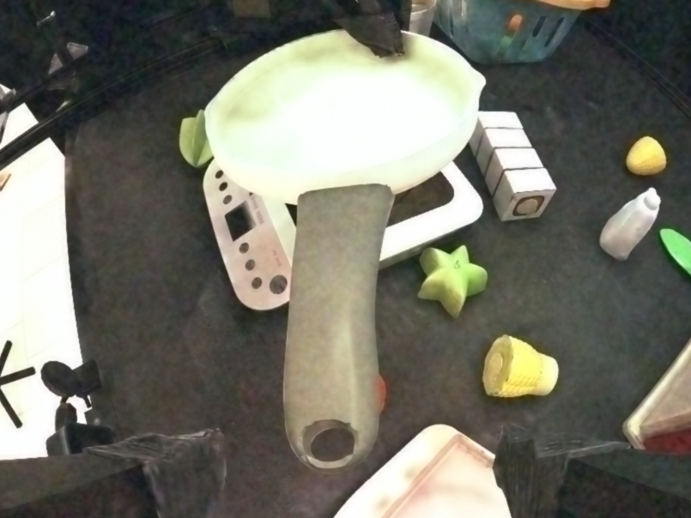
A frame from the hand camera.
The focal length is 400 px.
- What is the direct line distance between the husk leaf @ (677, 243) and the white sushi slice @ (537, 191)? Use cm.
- 16.8 cm
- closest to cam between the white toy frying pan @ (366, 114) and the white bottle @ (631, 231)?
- the white toy frying pan
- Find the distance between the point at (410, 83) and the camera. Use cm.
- 18.9 cm
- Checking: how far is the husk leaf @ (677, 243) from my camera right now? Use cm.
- 27.7 cm
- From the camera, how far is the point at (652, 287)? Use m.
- 0.261 m
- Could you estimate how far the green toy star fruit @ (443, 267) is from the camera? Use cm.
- 24.9 cm
